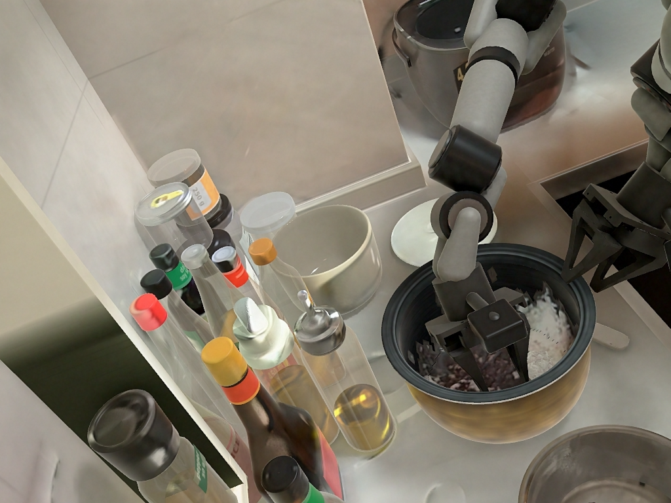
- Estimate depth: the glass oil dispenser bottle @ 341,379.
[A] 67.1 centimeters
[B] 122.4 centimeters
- [A]
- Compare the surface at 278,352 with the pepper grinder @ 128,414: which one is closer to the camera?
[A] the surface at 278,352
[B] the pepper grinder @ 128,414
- [B]
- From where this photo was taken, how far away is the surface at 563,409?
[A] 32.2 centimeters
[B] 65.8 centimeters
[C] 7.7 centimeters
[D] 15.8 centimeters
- [B]
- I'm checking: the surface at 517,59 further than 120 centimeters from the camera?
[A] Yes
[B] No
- [B]
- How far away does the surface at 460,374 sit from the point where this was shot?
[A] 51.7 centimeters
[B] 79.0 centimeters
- [B]
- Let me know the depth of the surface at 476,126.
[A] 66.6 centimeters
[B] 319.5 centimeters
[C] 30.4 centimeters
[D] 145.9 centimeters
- [A]
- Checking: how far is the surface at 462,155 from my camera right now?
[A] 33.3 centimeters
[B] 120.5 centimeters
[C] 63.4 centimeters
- [C]
